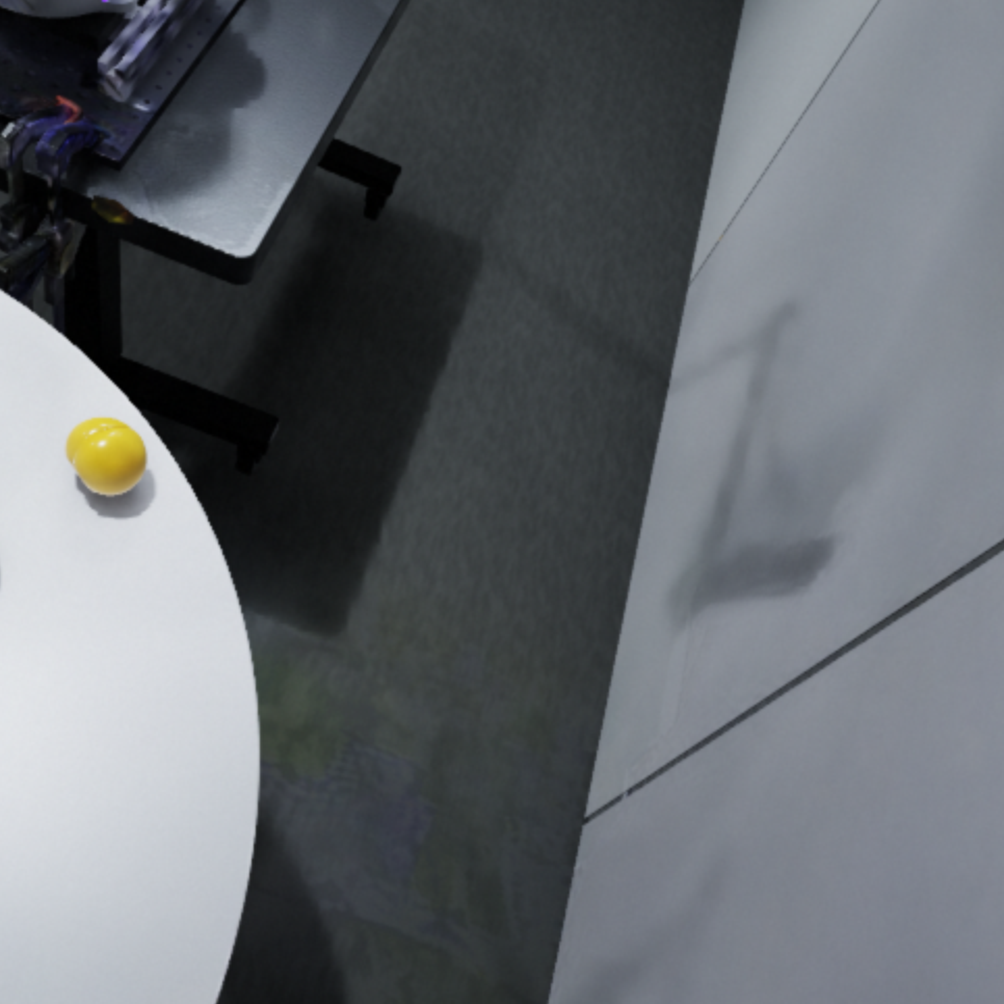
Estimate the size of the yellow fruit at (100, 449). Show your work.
Real span ≈ 6.1 cm
Edge pixels: (77, 425), (135, 484)
Apparent span = sqrt((135 - 77)^2 + (484 - 425)^2) = 83 px
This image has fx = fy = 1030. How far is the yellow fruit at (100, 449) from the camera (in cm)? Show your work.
Distance = focal length * real span / apparent span = 1030 * 6.1 / 83 = 75.7 cm
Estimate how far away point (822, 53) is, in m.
1.888
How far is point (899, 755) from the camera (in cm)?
86.1
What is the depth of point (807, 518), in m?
1.208
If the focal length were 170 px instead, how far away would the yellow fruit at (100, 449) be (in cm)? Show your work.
Distance = focal length * real span / apparent span = 170 * 6.1 / 83 = 12.5 cm
